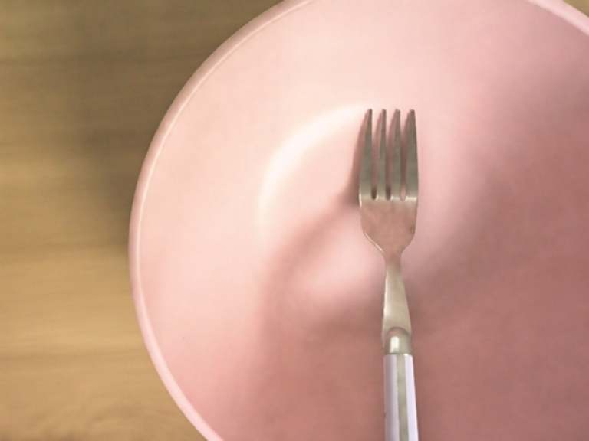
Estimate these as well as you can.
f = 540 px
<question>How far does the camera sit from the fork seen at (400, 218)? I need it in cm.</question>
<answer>25.4 cm</answer>
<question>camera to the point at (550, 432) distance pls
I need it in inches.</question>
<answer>8.5 in</answer>
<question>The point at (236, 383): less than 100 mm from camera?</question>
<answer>No</answer>
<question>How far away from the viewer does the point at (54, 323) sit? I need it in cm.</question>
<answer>28.9 cm</answer>
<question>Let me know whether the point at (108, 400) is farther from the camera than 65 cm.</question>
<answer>No</answer>
